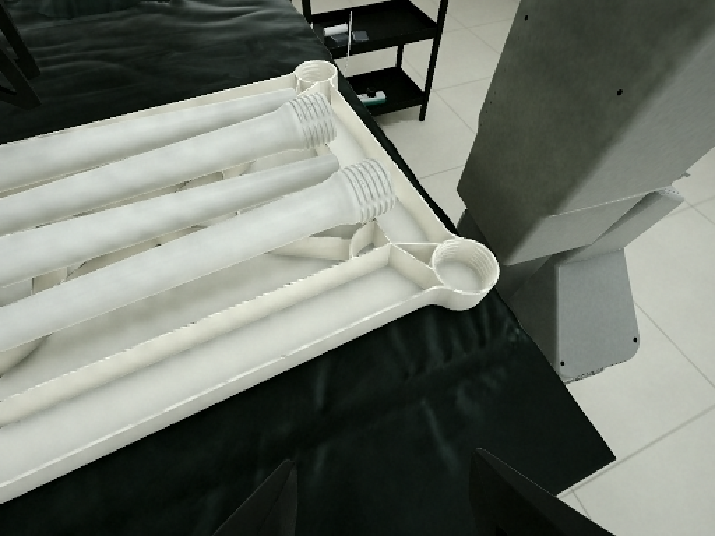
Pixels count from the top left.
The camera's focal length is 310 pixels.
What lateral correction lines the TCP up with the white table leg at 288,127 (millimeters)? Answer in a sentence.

For the fingers to line up with the white table leg at 288,127, the hand should shift 78 mm to the left.

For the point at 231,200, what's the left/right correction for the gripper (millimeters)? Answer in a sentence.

With respect to the gripper tips, the lateral displacement of the point at 231,200 is 124 mm to the left.

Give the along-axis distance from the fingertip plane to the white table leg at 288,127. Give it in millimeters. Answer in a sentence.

In the gripper's forward direction, the gap from the tips to the white table leg at 288,127 measures 273 mm.

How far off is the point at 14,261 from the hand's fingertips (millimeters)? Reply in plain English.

Straight-line range from the fingertips to the point at 14,261: 324 mm.

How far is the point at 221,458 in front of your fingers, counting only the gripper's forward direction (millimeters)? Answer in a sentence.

The approach-axis offset between the TCP and the point at 221,458 is 140 mm.

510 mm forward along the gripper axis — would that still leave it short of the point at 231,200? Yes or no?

no

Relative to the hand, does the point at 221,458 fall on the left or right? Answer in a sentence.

Measured against the claw, the point at 221,458 lies left.

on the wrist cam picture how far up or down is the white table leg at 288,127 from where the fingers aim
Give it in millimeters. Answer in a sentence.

Looking through the wrist camera, the vertical separation between the gripper's forward line and the white table leg at 288,127 is 152 mm up.

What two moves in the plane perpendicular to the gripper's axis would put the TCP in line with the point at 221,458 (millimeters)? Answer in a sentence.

The in-plane displacement from the gripper axis to the point at 221,458 amounts to 110 mm to the left and 118 mm down.

